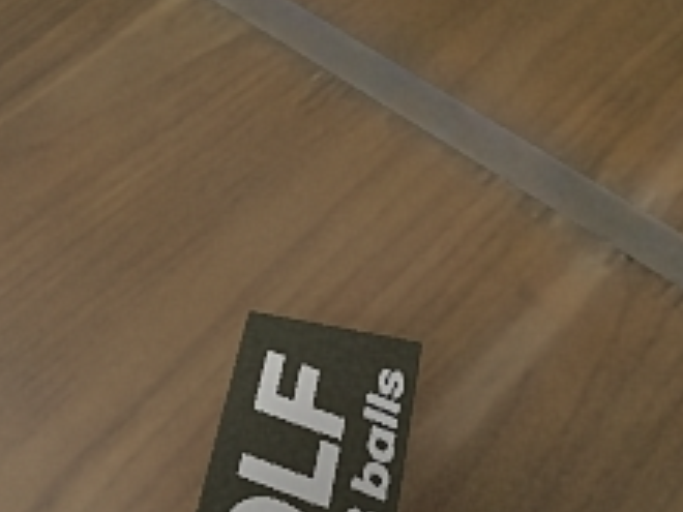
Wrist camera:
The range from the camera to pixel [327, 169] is thirty-four centimetres.
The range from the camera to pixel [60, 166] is thirty-four centimetres.
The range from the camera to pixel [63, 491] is twenty-seven centimetres.
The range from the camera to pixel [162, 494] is twenty-seven centimetres.
